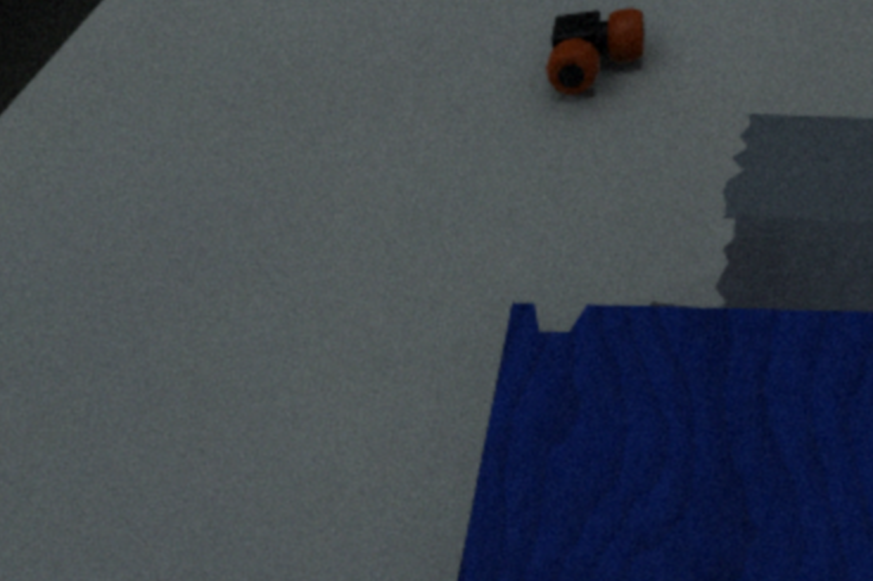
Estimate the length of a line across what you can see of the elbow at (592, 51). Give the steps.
Physical size ≈ 3.4 cm
Edge pixels: (550, 54), (644, 48)
Apparent size = √((644 − 550)² + (54 − 48)²) = 94 px
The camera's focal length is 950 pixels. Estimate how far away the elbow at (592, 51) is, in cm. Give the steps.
Distance = focal length × physical size / apparent size = 950 × 3.4 / 94 = 34.4 cm
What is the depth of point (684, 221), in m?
0.291
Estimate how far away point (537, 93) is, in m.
0.349
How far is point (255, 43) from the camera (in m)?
0.419
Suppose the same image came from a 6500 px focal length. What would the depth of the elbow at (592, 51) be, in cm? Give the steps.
Distance = focal length × physical size / apparent size = 6500 × 3.4 / 94 = 235.1 cm
